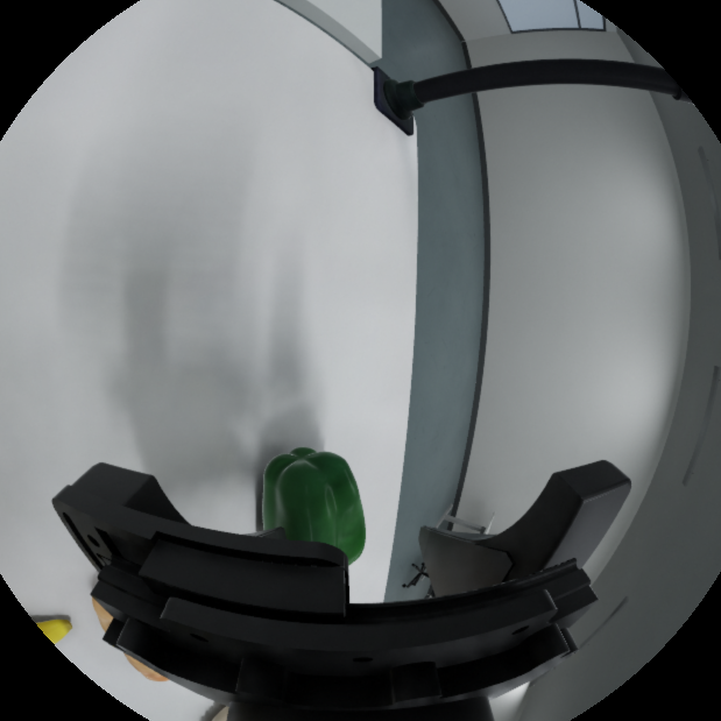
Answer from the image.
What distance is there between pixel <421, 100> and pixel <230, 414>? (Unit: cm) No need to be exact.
33 centimeters
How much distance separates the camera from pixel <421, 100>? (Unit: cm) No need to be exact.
21 centimeters
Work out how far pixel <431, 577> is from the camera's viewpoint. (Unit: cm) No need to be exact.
11 centimeters
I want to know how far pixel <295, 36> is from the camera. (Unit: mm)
119 millimeters
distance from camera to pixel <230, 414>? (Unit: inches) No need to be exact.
6 inches
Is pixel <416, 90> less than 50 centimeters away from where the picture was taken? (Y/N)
Y
